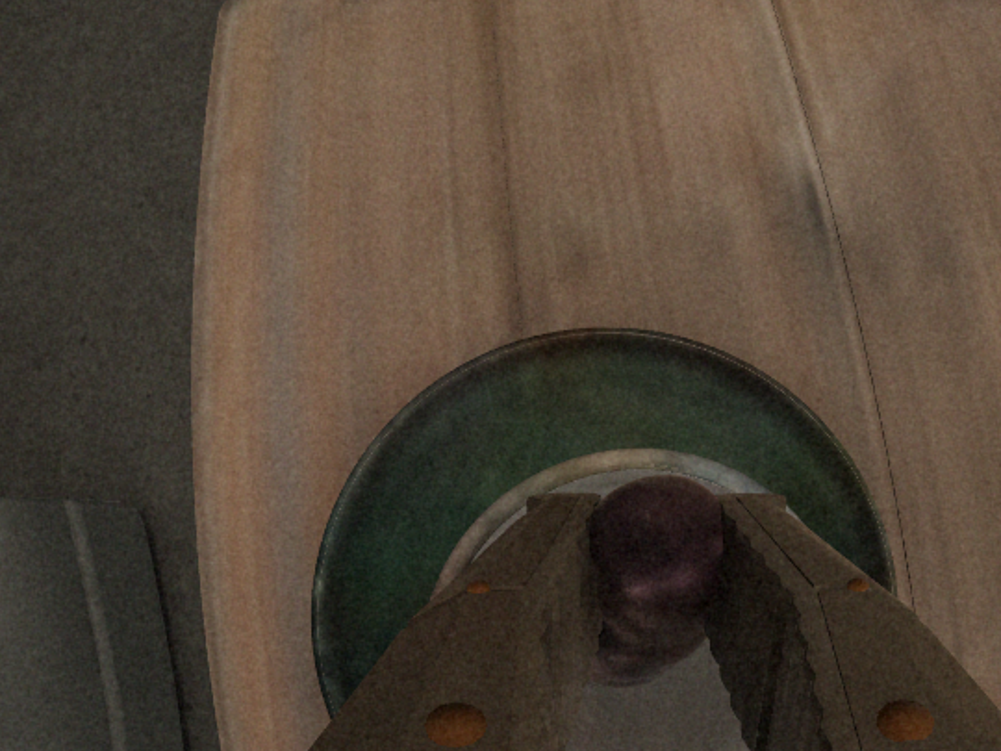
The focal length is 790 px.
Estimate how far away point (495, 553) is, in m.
0.117
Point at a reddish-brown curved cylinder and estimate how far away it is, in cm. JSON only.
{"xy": [660, 557], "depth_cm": 11.9}
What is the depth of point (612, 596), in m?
0.132
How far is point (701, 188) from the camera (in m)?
0.359
